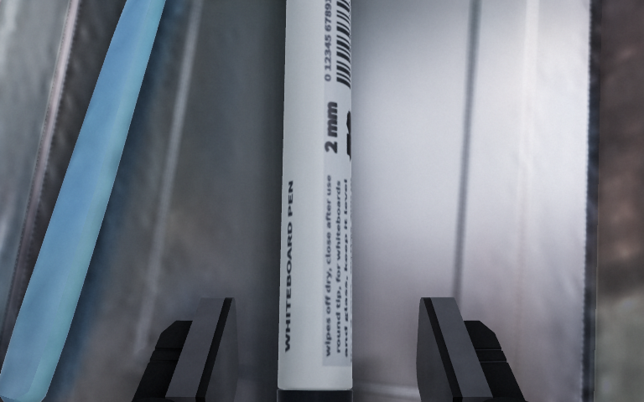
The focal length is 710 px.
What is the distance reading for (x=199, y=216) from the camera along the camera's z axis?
0.601 feet

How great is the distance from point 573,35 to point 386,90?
5.4cm

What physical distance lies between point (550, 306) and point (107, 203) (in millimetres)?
116

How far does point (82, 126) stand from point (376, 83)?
0.078 m

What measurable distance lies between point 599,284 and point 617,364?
2.0cm

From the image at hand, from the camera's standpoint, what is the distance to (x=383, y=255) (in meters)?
0.181

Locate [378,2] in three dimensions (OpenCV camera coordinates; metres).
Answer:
(0.016, -0.055, 0.197)

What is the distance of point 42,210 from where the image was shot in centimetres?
18.3

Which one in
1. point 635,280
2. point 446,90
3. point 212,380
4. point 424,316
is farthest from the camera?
point 446,90

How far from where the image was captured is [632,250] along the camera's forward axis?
0.565 ft

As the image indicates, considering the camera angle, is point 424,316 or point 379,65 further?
point 379,65

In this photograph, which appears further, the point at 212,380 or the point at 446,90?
the point at 446,90

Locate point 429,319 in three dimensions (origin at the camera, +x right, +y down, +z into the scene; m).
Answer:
(0.021, 0.023, 0.140)

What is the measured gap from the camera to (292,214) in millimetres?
167

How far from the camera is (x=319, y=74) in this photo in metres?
0.173

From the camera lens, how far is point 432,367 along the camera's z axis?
0.451 ft

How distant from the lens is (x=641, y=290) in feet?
0.551

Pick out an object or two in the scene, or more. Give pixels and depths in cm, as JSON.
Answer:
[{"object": "black marker", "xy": [328, 103], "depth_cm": 17.2}, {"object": "light blue toothbrush", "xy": [135, 36], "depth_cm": 18.5}]
